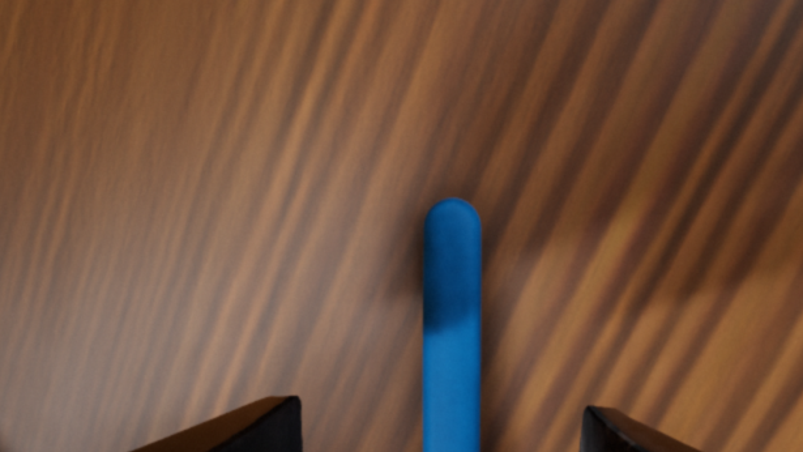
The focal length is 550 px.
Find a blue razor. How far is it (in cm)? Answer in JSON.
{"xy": [457, 284], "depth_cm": 9.3}
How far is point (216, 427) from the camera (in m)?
0.057
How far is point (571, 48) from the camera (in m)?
0.093
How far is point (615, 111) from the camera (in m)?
0.096
